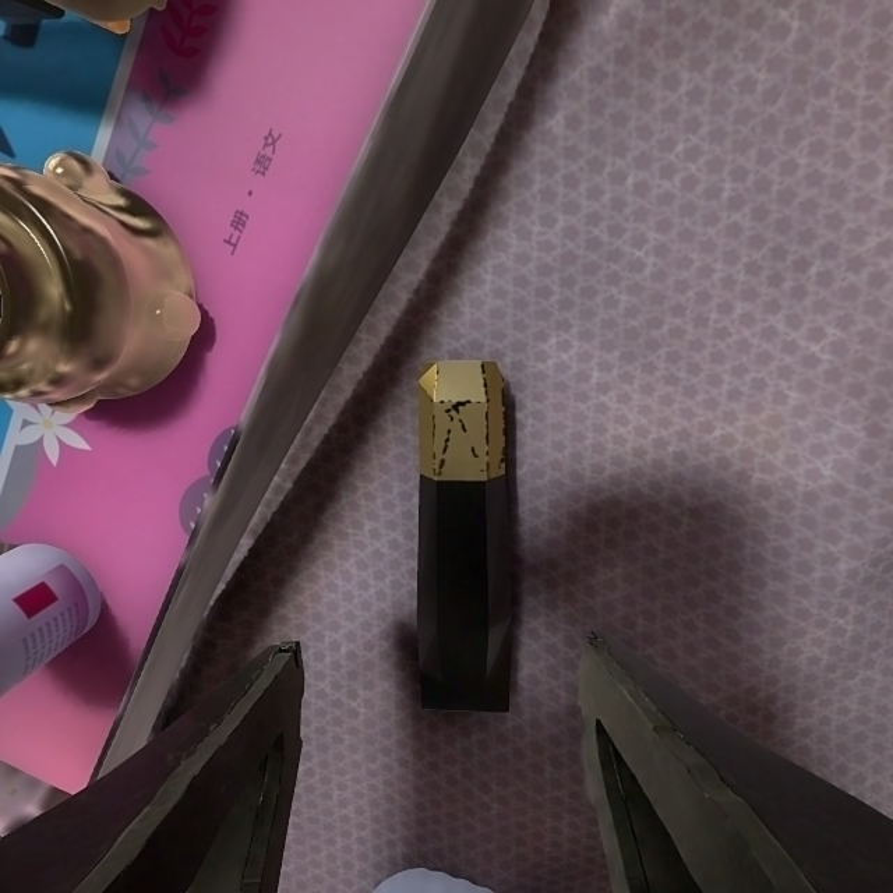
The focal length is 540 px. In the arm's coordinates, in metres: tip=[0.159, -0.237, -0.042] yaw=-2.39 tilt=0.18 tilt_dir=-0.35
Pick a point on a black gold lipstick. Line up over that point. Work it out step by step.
Black gold lipstick: at (462, 667)
Where the gripper would land: (450, 587)
Error right in the image: about 0.003 m
Error up in the image: about -0.022 m
Image right, in the arm's axes = (cos(yaw), sin(yaw)) = (cos(-2.39), sin(-2.39)) = (-0.731, -0.683)
Image up, in the arm's axes = (-sin(yaw), cos(yaw)) = (0.683, -0.731)
Move = error right * image right + error up * image up = 0.003 * (-0.731, -0.683) + (-0.022) * (0.683, -0.731) = (-0.017, 0.014) m
Target = tip + move = (0.159, -0.237) + (-0.017, 0.014) = (0.142, -0.223) m
Length of the move = sqrt((-0.017)^2 + 0.014^2) = 0.022 m
Lined up before the move (within 0.02 m)? 0.022 >= 0.02, so no
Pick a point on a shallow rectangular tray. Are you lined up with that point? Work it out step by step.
Shallow rectangular tray: at (426, 136)
Where the gripper would land: (450, 587)
Error right in the image: about -0.001 m
Error up in the image: about 0.090 m
Image right, in the arm's axes = (cos(yaw), sin(yaw)) = (cos(-2.39), sin(-2.39)) = (-0.731, -0.683)
Image up, in the arm's axes = (-sin(yaw), cos(yaw)) = (0.683, -0.731)
Move = error right * image right + error up * image up = -0.001 * (-0.731, -0.683) + 0.090 * (0.683, -0.731) = (0.062, -0.065) m
Target = tip + move = (0.159, -0.237) + (0.062, -0.065) = (0.221, -0.302) m
Length of the move = sqrt(0.062^2 + (-0.065)^2) = 0.090 m
Lined up (within 0.02 m)? 0.090 >= 0.02, so no
